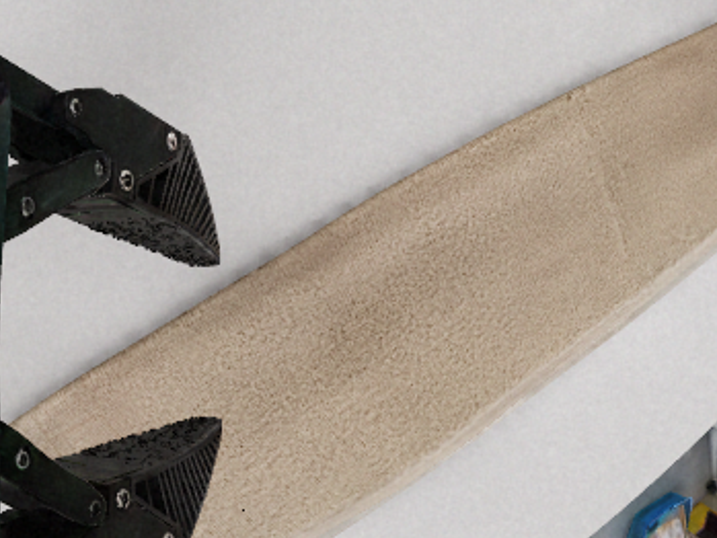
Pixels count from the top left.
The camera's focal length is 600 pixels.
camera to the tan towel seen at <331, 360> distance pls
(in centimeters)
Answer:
The tan towel seen at <331, 360> sits about 31.4 cm away.
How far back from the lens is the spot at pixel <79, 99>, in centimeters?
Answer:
It's roughly 11.4 cm from the lens.
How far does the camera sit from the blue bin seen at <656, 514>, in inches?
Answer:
Around 66.7 in.
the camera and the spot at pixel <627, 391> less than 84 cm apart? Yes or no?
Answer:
yes
